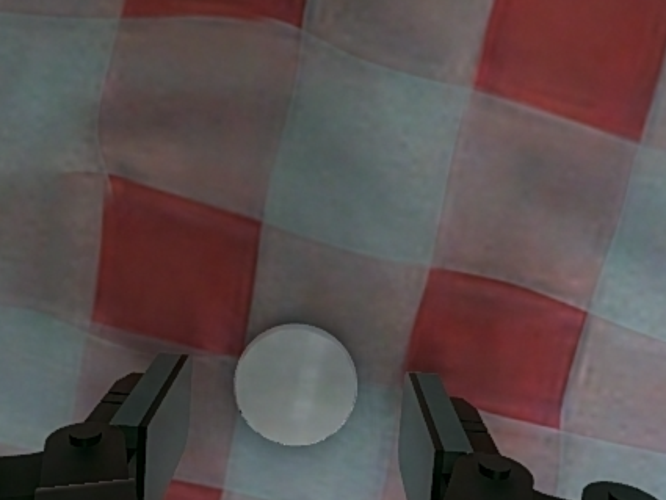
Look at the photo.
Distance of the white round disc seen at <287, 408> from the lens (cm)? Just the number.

16.4

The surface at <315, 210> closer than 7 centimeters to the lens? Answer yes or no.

No

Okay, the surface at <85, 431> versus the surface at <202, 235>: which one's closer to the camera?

surface at <85, 431>

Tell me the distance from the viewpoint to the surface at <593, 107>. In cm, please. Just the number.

15.7

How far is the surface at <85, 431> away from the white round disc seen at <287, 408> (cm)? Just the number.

6.3

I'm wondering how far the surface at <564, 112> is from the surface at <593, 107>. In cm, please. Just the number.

0.7

